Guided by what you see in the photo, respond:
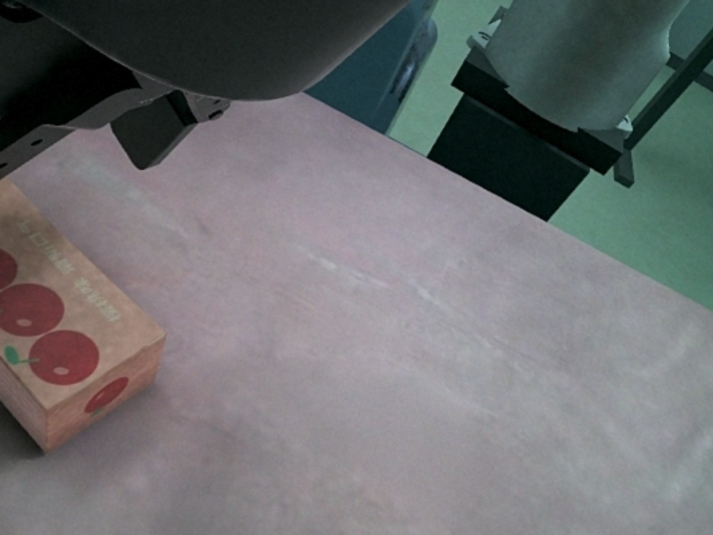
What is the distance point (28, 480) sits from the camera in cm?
20.0

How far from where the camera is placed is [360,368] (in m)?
0.284

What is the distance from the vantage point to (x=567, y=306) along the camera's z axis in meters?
0.381

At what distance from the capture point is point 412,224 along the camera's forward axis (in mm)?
375

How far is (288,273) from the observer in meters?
0.306

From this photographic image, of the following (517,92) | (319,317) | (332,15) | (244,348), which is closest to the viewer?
(332,15)

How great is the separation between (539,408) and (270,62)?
27.4 cm

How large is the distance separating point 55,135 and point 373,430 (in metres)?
0.191

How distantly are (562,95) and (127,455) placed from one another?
17.89 inches

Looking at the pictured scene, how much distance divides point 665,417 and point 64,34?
369 mm

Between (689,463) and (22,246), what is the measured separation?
0.358 m

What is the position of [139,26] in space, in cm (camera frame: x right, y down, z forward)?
(-2.9, -3.2, 7.7)

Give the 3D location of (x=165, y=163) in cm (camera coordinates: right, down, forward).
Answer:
(-10.8, -5.9, 32.5)

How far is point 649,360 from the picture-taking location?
1.235 ft

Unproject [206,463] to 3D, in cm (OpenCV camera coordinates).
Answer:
(-5.9, 7.7, 22.6)

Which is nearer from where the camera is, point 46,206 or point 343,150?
point 46,206

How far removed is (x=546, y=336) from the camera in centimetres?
35.3

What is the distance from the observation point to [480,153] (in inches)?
22.05

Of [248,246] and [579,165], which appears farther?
[579,165]

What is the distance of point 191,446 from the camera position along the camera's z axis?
0.748ft

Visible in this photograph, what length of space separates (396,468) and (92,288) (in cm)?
14.8

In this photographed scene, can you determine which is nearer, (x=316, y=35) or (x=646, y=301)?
(x=316, y=35)

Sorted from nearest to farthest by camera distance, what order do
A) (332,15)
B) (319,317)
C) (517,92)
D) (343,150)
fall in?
1. (332,15)
2. (319,317)
3. (343,150)
4. (517,92)
